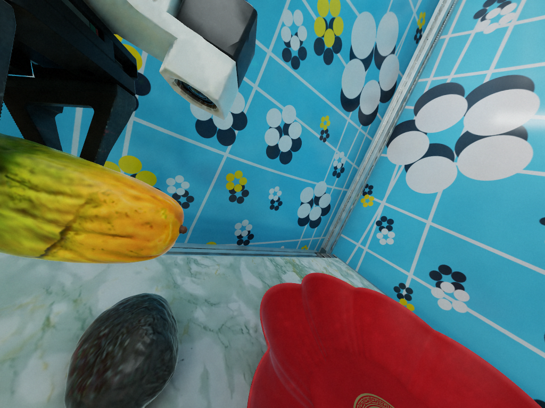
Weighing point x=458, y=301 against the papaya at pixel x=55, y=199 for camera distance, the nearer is the papaya at pixel x=55, y=199.
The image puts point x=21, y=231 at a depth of 71 millimetres.
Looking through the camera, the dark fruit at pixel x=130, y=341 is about 105 millimetres away.
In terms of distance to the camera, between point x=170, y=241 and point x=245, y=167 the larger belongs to point x=245, y=167.
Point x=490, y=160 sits 347 millimetres from the camera.
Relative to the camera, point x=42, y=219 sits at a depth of 72 millimetres.
